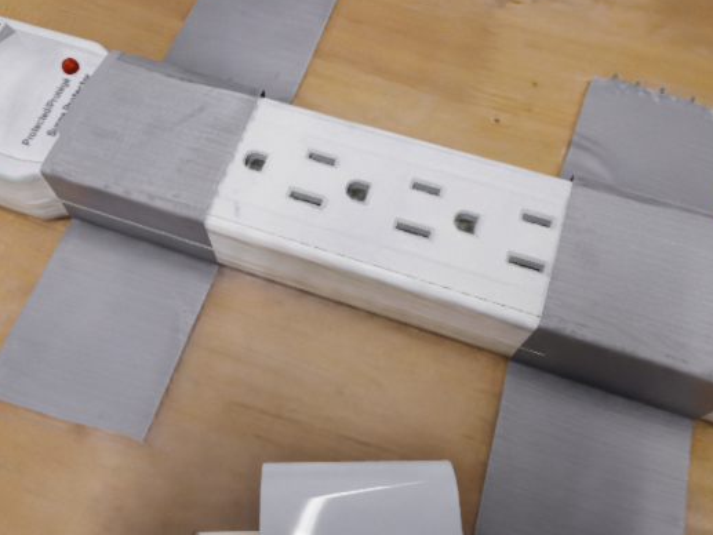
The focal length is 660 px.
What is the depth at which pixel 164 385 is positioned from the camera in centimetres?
17.2

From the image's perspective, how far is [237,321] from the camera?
0.595ft

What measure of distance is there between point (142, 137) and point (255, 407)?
7.8cm

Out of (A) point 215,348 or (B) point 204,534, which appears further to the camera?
(A) point 215,348

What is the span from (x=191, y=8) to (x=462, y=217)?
13.1 cm

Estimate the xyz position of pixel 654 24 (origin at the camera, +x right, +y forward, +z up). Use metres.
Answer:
(0.103, 0.234, 0.085)

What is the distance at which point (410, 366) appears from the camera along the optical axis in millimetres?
179

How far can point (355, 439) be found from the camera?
170 mm

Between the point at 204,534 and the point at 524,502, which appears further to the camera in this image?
the point at 524,502

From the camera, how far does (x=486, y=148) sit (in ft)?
0.687

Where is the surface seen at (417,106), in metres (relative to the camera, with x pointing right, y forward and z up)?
(0.019, 0.215, 0.053)

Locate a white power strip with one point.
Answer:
(403, 229)

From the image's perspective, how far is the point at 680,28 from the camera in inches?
9.19

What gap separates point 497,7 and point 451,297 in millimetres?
127

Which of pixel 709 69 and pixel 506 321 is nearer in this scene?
pixel 506 321

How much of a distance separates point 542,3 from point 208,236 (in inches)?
5.92

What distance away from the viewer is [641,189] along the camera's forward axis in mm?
204

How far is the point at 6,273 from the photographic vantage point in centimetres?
18.4

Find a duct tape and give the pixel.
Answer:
(152, 128)
